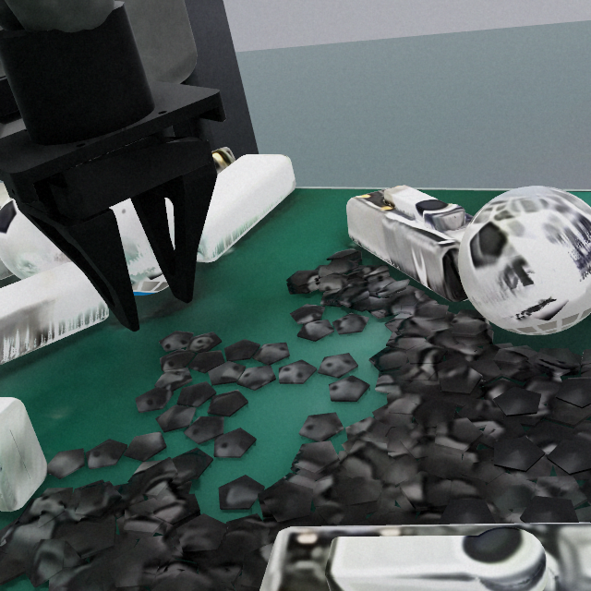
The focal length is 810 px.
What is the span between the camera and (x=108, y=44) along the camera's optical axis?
12.86 inches

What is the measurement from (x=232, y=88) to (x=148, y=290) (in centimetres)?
34.0

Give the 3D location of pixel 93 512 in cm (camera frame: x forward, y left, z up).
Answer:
(30.6, 7.7, -8.2)

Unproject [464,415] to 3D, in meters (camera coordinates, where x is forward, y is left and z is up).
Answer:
(0.313, -0.066, -0.047)

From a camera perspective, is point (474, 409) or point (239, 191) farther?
point (239, 191)

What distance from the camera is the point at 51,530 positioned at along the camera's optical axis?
30.4 centimetres

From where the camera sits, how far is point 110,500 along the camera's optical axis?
30.9 cm

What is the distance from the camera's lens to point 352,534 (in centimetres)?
23.7

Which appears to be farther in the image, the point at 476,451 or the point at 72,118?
the point at 72,118

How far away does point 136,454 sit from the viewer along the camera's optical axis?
13.17 inches

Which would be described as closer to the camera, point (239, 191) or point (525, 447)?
point (525, 447)

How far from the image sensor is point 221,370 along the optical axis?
375 millimetres

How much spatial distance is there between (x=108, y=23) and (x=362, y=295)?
0.174 m

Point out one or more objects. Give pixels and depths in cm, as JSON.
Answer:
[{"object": "dark grey chunk", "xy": [334, 507], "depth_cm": 28.1}]

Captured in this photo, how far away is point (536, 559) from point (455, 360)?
0.467 ft

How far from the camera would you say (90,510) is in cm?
30.7

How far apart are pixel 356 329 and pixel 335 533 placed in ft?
0.514

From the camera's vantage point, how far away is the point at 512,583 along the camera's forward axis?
0.659 feet
